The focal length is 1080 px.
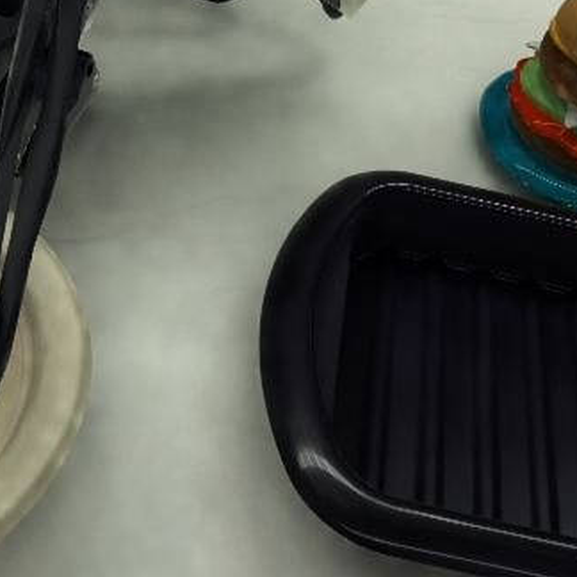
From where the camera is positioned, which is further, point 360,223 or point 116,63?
point 116,63

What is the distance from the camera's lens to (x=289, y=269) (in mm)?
337

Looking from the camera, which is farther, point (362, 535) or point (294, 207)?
point (294, 207)

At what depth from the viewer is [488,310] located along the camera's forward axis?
0.381 m

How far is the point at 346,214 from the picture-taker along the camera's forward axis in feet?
1.179

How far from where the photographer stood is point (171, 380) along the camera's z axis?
0.337 metres

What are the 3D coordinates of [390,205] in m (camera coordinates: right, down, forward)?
(0.036, -0.029, 0.379)

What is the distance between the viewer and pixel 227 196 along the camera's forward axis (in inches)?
15.78

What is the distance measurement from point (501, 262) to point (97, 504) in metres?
0.173

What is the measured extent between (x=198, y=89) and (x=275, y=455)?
179mm

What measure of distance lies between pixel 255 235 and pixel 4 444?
0.144 metres

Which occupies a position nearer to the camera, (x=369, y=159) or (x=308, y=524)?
(x=308, y=524)

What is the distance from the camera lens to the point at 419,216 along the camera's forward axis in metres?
0.383

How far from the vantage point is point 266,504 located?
1.029 feet

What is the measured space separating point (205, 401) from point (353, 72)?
0.647ft

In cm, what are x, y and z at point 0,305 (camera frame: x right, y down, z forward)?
(-4.4, 0.3, 16.3)

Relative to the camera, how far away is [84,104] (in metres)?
0.402
